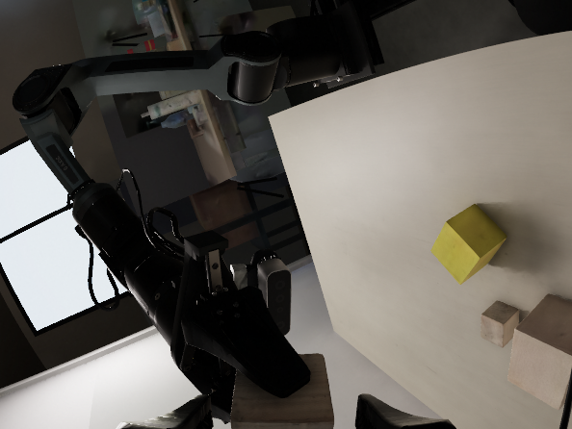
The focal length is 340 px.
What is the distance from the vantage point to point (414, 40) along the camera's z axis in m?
1.192

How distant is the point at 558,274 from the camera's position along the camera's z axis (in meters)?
0.292

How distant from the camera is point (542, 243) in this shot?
304mm

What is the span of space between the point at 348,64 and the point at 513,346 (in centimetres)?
41.1

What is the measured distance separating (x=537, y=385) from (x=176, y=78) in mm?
556

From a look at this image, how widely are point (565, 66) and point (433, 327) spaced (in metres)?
0.477

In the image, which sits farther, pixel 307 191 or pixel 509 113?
pixel 307 191

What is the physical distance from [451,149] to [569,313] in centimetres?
24.1

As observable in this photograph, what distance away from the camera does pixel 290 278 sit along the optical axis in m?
0.281

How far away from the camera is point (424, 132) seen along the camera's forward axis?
0.423 meters

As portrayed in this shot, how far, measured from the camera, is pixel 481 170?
357mm

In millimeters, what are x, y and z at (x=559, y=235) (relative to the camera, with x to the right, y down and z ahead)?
(289, 17, 280)

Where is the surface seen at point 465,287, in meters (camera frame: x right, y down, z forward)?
(0.265, 0.103, 0.448)

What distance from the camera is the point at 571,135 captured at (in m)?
0.235

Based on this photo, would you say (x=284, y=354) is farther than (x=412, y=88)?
No

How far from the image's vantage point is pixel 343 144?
24.34 inches
